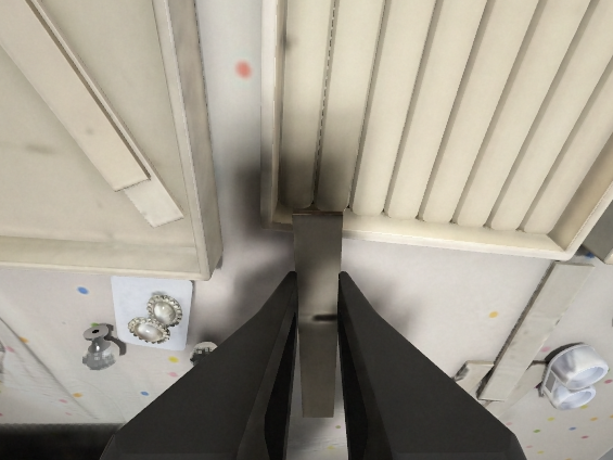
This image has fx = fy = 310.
distance camera the point at (x=308, y=111)
Answer in millimetres.
Roughly 109 millimetres.
I'd like the distance from the camera to the point at (x=554, y=47). Answer in millimetres.
I'd estimate 95 millimetres.
Tell me how far into the scene the medium beige divider near (x=313, y=239) sits, measured from the camera. Answer in millimetres.
The camera is 103 millimetres from the medium beige divider near (x=313, y=239).
If I'm looking through this camera, how far away is the point at (x=68, y=145), in millimetres?
I'd say 131 millimetres.
distance from camera to the long beige divider near (x=153, y=189), in millimetres?
Approximately 135 millimetres.
Give me the direct distance from the point at (x=554, y=47) to the medium beige divider near (x=313, y=239). Answer in millimetres.
Somewhere around 96 millimetres.
